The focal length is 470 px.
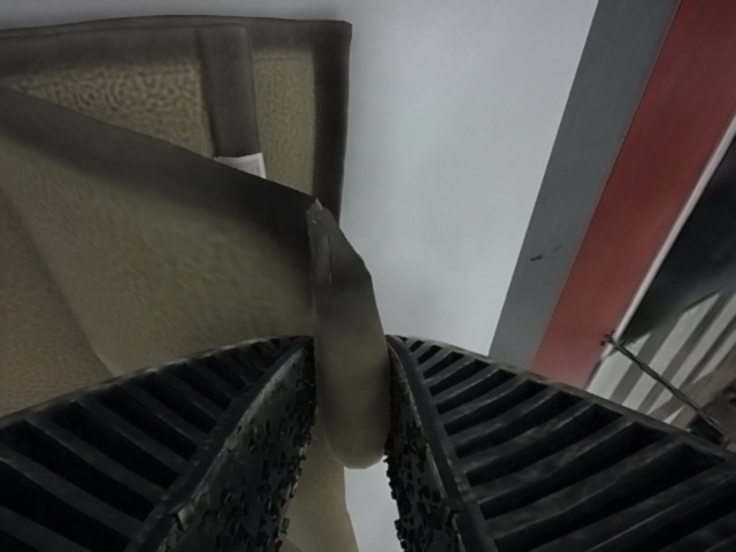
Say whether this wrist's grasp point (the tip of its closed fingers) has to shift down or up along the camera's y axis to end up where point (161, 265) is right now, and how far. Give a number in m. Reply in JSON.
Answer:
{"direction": "up", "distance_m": 0.017}

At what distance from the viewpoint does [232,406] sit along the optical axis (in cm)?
4.3

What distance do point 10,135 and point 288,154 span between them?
109 mm

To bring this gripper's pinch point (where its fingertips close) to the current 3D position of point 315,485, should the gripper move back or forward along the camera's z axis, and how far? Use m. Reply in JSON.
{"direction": "forward", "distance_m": 0.035}

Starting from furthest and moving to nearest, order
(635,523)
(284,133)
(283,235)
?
(284,133)
(283,235)
(635,523)

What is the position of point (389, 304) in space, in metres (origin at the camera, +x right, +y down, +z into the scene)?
(0.013, 0.017, 0.289)

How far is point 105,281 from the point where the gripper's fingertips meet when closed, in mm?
64

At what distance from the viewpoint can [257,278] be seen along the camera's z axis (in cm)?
7.7

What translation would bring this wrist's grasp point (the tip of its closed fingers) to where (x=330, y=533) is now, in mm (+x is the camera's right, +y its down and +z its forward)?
(-7, 56, 57)

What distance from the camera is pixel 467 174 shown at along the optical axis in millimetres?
255

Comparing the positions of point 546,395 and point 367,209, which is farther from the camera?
point 367,209

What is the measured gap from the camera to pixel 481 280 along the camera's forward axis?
326 millimetres

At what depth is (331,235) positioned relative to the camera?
0.197 ft

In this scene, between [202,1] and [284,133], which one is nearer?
[202,1]

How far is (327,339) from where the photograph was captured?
2.31 inches

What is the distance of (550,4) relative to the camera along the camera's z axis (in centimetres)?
21.5

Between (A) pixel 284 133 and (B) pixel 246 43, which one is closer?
(B) pixel 246 43

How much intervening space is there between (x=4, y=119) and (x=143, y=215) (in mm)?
35

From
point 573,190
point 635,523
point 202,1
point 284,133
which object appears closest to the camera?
point 635,523

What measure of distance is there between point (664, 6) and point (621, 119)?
0.363 metres

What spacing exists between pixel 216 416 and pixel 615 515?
0.104 ft

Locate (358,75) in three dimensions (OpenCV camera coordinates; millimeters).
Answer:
(-4, -81, 188)

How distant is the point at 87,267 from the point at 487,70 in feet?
0.623

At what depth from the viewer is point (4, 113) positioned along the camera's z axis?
3.32 inches

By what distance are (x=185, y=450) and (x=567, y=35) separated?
0.854 feet

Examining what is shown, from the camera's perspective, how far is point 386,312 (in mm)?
293

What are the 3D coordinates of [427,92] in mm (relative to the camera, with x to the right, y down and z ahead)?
(27, -82, 210)
